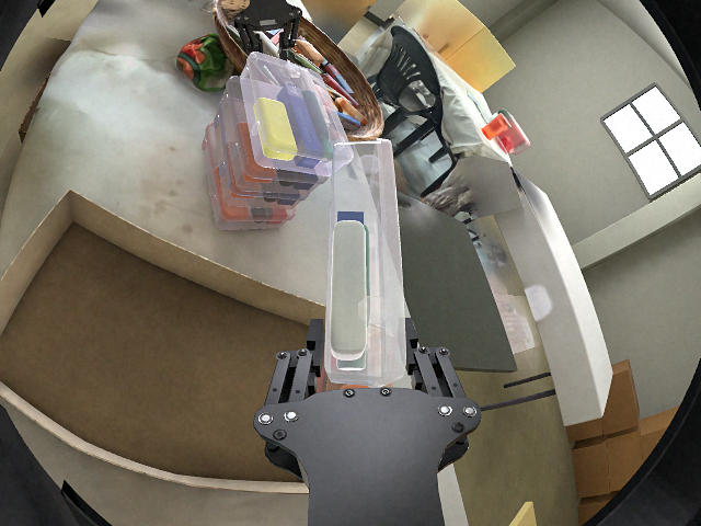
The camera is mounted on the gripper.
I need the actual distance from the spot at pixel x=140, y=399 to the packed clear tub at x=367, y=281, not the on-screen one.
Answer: roughly 10.0 in
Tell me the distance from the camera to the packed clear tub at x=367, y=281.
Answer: roughly 6.7 in
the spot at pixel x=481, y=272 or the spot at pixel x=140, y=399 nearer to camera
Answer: the spot at pixel x=140, y=399
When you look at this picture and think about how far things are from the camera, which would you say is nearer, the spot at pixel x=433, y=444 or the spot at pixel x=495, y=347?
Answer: the spot at pixel x=433, y=444
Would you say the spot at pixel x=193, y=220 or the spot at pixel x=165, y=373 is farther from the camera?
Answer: the spot at pixel x=193, y=220
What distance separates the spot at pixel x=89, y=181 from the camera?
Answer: roughly 11.5 in
